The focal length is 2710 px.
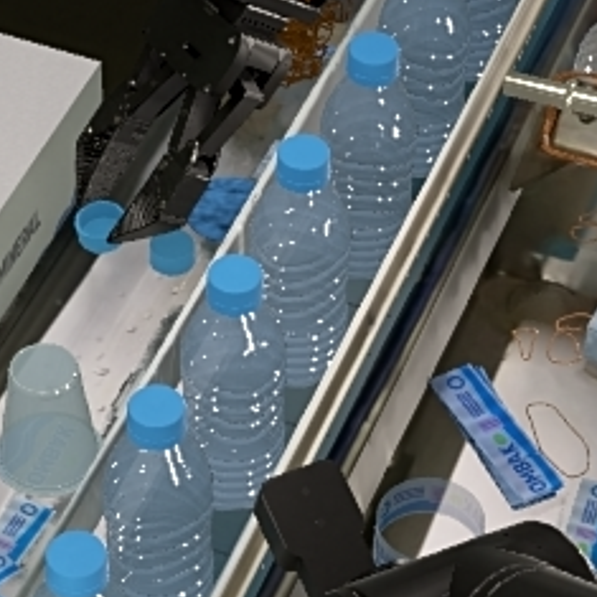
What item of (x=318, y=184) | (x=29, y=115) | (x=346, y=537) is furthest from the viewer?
(x=29, y=115)

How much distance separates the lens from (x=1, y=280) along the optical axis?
1854 millimetres

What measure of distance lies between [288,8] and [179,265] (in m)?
0.25

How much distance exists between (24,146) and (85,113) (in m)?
0.08

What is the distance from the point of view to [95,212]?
180.6cm

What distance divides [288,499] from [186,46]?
399 mm

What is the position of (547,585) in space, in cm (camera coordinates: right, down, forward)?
(11.3, 13.0, 122.9)

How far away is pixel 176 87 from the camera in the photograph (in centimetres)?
177.8

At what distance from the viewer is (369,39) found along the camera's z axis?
5.606ft

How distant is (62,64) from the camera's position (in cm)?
191.8

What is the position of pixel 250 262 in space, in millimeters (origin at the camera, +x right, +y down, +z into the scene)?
(-28, -21, 1568)

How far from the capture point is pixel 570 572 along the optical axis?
128.8 cm

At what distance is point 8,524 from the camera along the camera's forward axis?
5.793 ft

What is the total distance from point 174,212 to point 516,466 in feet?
0.93

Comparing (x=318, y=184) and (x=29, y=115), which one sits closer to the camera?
(x=318, y=184)

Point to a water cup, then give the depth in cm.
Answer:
(54, 428), 175.4 cm

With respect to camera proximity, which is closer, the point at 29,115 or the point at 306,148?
the point at 306,148

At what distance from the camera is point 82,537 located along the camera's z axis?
142.4 centimetres
